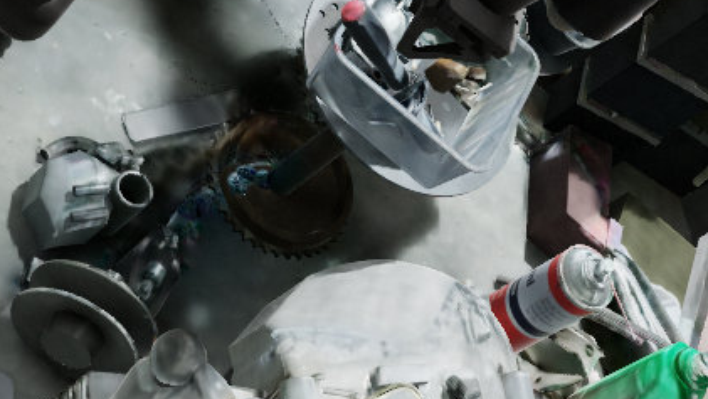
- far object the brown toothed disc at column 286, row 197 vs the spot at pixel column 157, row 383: brown toothed disc at column 286, row 197
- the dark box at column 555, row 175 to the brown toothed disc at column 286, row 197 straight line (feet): 1.0
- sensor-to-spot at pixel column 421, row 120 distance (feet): 4.9
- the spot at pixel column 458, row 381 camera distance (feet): 4.9
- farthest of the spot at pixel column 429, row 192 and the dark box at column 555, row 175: dark box at column 555, row 175
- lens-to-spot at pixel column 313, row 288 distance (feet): 5.0
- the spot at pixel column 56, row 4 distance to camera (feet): 5.1
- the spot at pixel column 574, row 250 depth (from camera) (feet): 5.5
